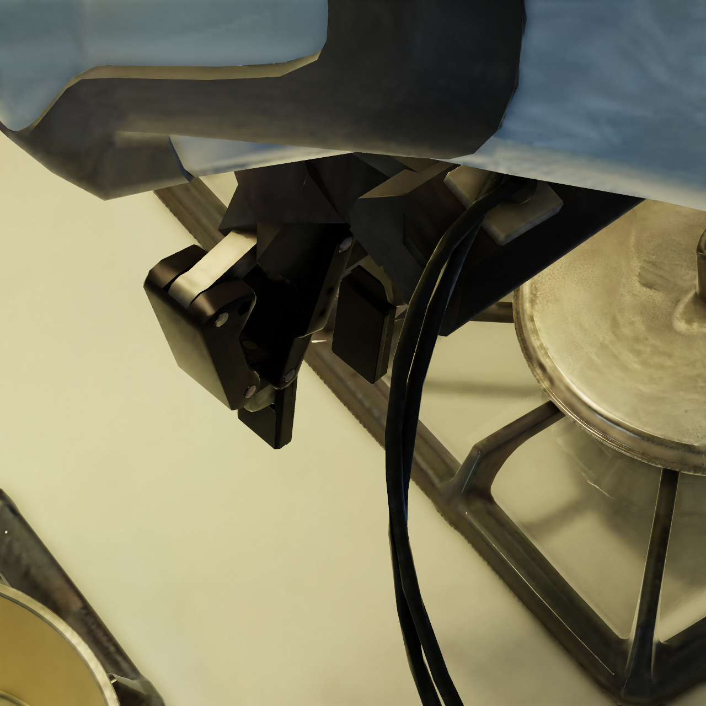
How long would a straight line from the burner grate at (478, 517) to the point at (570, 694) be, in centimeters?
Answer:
8.2 cm.
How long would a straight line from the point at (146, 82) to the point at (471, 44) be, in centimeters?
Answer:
11.6 cm.
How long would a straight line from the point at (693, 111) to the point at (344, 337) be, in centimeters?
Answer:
49.9 cm.
